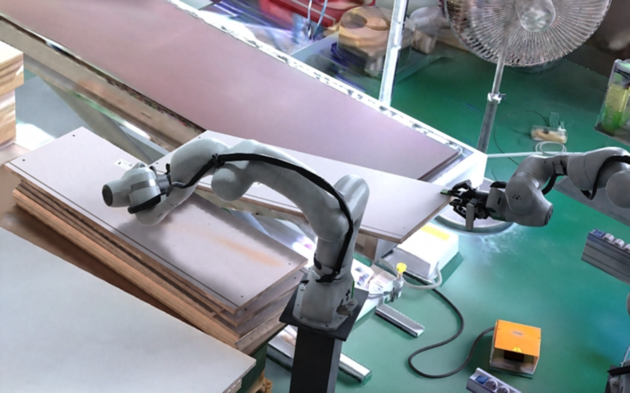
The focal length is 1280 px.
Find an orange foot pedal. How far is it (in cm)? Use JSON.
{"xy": [509, 359], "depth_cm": 506.4}
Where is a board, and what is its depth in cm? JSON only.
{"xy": [222, 264], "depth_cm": 397.3}
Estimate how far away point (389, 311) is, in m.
5.238
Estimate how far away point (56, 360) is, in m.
3.535
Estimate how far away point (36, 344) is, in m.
3.575
